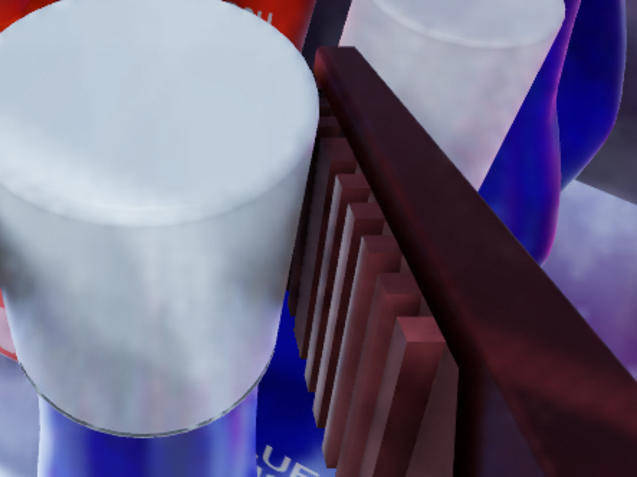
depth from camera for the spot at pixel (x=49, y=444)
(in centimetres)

About 8.1 cm.

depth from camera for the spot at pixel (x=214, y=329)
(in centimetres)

About 5.9 cm.

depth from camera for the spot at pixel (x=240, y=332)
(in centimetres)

About 6.3 cm.

